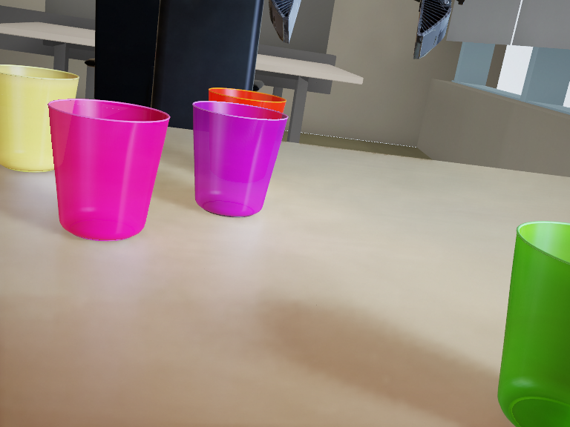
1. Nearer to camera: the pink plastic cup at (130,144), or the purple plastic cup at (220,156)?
The pink plastic cup.
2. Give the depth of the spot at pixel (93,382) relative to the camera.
26.5 centimetres.
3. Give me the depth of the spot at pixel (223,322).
33.4 centimetres.
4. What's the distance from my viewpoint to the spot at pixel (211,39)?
92.0 centimetres.
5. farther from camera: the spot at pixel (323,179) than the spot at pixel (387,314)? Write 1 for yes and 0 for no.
1
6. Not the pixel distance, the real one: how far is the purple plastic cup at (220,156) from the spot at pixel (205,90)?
48.0 centimetres.
